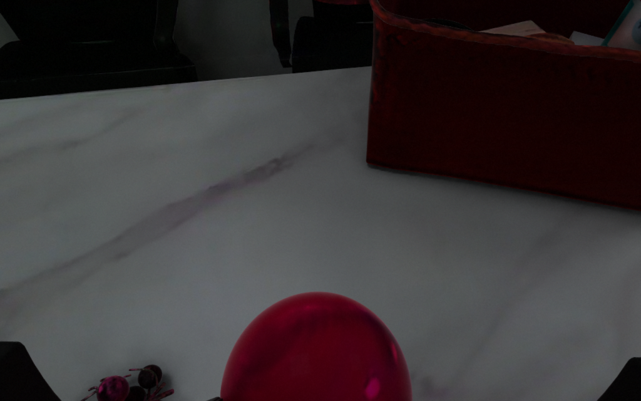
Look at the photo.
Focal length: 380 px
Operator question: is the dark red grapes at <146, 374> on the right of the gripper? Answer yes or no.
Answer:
No.
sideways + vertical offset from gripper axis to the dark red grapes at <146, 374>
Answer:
Left: 12.7 centimetres, then down: 9.8 centimetres.
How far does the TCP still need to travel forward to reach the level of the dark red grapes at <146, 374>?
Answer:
Approx. 10.9 centimetres.
